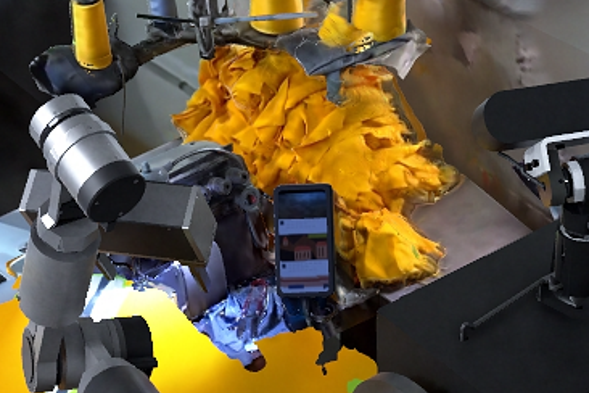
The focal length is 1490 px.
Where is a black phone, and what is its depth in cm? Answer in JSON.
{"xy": [292, 234], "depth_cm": 205.3}
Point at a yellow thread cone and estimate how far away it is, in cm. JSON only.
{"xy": [92, 26], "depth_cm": 215.2}
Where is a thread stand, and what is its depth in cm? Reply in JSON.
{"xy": [210, 20], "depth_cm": 205.0}
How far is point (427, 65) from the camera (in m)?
2.522
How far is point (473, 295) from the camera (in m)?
1.246
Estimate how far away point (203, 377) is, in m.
1.904
